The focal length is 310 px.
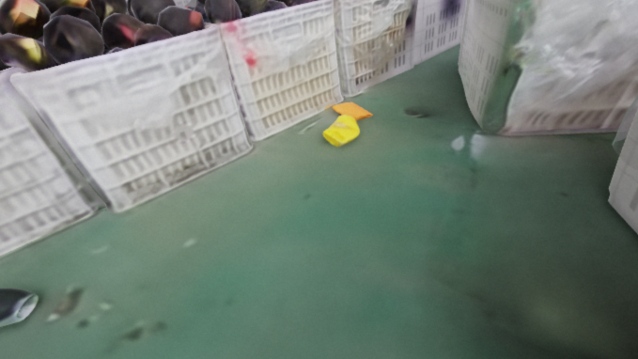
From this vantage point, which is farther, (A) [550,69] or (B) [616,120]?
(B) [616,120]

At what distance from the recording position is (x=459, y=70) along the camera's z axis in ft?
3.28

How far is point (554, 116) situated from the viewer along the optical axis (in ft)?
2.11

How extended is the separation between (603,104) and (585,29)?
0.18 meters

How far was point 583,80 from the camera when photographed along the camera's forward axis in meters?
0.57

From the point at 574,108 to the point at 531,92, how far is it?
4.03 inches

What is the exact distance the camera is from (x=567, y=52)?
549 millimetres

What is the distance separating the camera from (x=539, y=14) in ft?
1.73

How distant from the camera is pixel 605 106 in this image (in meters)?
0.61

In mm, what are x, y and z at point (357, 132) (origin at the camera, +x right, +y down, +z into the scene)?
(95, -113, 759)

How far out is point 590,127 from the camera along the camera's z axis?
0.64 m

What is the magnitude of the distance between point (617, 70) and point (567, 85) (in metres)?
0.08

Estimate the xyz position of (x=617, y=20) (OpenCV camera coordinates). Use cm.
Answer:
(48.5, -25.8, 49.9)

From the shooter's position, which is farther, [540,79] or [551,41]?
[540,79]

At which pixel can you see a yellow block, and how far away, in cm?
[348,129], 75.6 cm

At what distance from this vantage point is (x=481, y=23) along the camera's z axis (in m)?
0.71

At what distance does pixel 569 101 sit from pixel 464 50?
0.40 m

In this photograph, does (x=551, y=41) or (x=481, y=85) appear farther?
(x=481, y=85)
